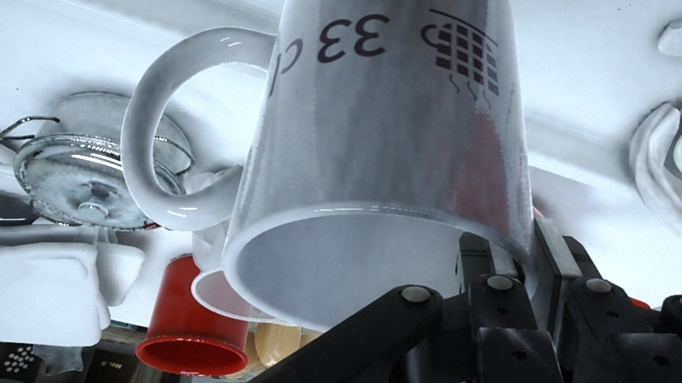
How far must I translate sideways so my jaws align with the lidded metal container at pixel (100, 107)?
8.3in left
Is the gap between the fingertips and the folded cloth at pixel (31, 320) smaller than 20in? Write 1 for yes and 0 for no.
1
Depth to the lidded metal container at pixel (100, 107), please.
13.1in
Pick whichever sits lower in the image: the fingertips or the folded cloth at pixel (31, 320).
the folded cloth at pixel (31, 320)
